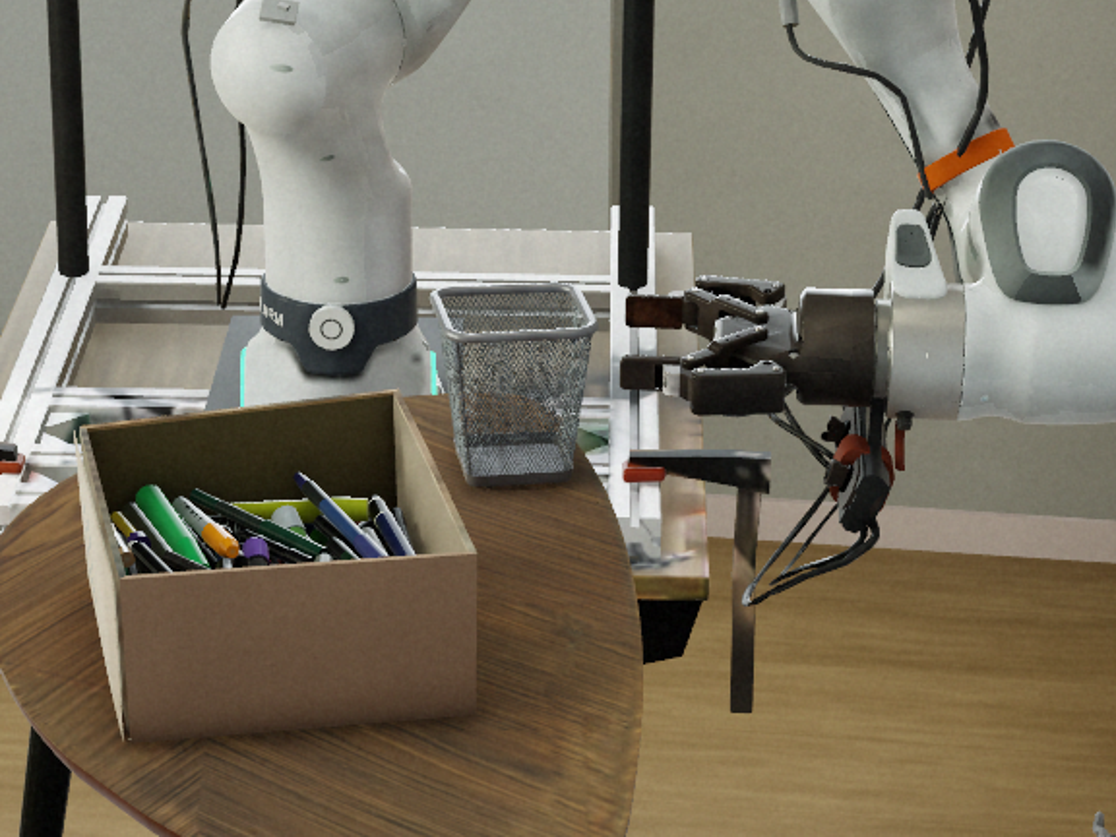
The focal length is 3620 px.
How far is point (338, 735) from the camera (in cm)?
201.6
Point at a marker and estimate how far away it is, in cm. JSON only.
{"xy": [196, 522], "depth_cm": 213.5}
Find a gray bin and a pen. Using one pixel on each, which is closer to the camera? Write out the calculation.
Gray bin: at (508, 469), depth ≈ 236.4 cm
Pen: at (396, 535), depth ≈ 214.0 cm
Compare the depths: 214.0 < 236.4
Closer: pen
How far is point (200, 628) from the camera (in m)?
1.983
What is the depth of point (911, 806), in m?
4.121
